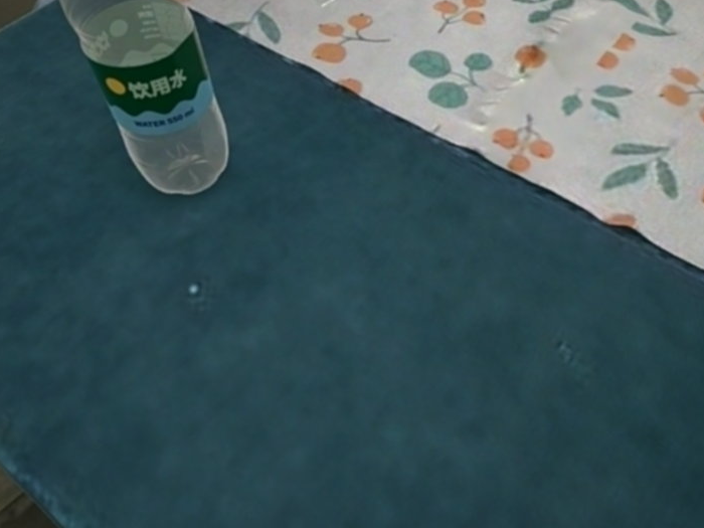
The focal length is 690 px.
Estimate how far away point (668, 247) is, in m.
0.446
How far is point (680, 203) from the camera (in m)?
0.471
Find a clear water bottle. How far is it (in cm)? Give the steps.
Position in the image: (131, 38)
Edge pixels: (84, 53), (189, 12)
Span in pixels = sqrt((189 - 84)**2 + (53 - 12)**2) = 113 px
Actual span ~ 6.2 cm
Distance = focal length * actual span / span in pixels = 690 * 6.2 / 113 = 37.9 cm
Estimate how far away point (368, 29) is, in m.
0.593
